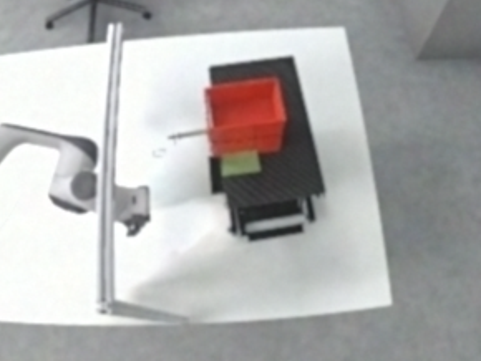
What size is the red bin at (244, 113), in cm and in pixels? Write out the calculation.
True size: about 16.7 cm
Edges: (205, 116), (283, 106)
Size in pixels = sqrt((283 - 205)^2 + (116 - 106)^2) = 79 px
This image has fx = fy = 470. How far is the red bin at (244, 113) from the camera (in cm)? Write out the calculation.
Distance = focal length * true size / size in pixels = 470 * 16.7 / 79 = 99.4 cm
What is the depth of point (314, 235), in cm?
130.2
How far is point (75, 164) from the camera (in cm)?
101.7
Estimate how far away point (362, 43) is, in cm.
245.6
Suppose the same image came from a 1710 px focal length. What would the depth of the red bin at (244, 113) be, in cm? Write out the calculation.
Distance = focal length * true size / size in pixels = 1710 * 16.7 / 79 = 361.5 cm
